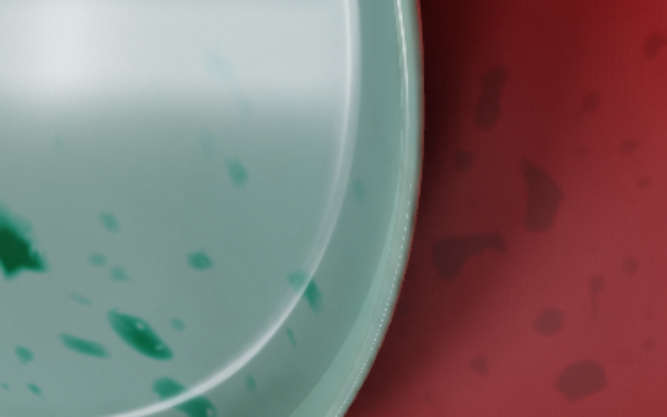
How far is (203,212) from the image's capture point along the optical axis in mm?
193

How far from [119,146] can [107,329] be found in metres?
0.032

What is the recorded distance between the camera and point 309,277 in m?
0.190

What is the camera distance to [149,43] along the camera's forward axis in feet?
0.606

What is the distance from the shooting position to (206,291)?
0.655ft

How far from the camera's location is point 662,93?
16.0 centimetres

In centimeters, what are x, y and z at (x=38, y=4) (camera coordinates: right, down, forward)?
(-4.0, -2.7, 18.9)

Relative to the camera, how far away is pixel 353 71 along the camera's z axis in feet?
0.568

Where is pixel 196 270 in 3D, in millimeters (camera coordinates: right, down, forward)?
(-20, 9, 199)

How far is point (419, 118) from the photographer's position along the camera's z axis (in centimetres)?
15.0

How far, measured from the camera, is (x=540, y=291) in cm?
17.7

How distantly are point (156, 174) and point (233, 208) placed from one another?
12mm

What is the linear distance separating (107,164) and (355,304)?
0.141 ft

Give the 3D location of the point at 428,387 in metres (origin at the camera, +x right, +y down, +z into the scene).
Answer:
(0.013, 0.025, 0.191)

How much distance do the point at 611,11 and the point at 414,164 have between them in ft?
0.099

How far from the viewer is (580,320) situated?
0.175 m
